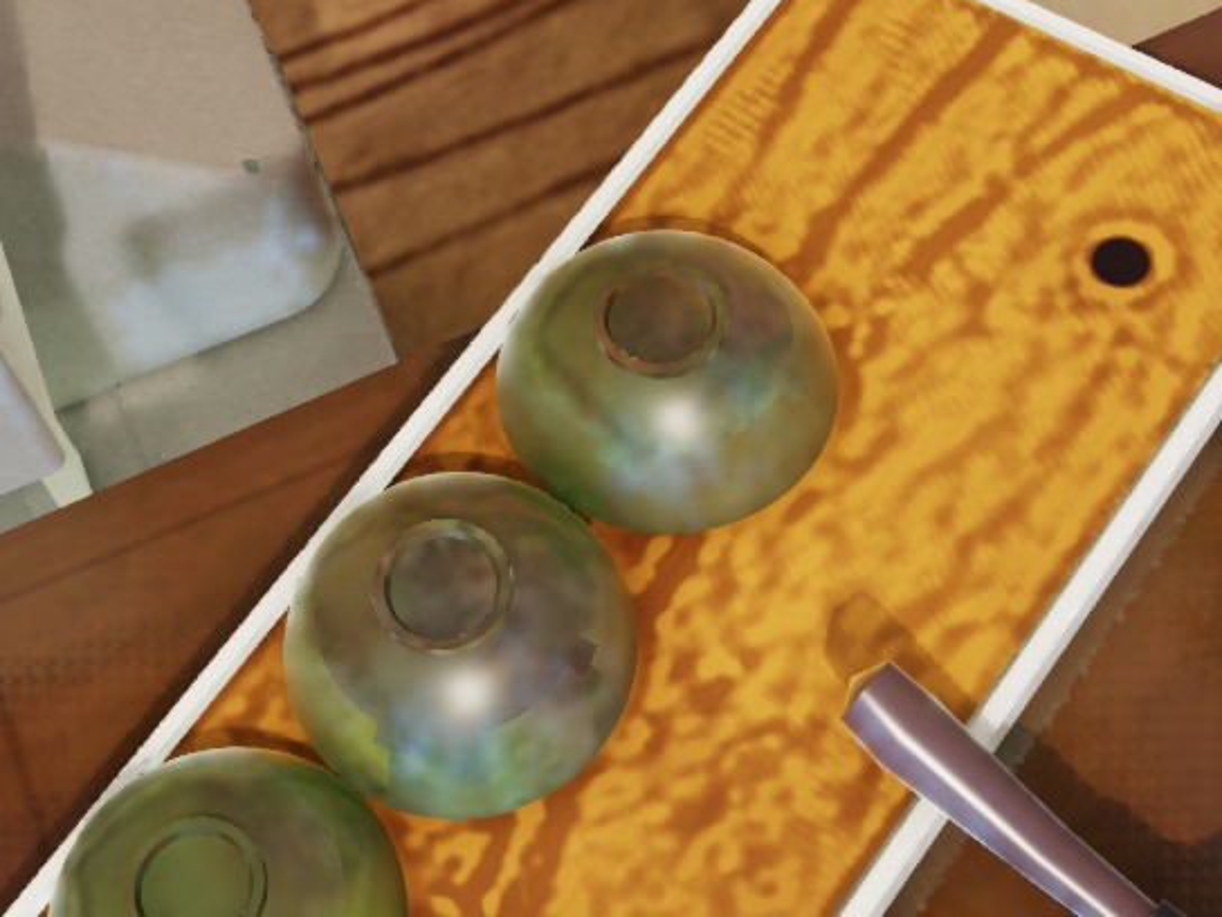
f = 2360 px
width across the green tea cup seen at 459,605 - 3.1 inches
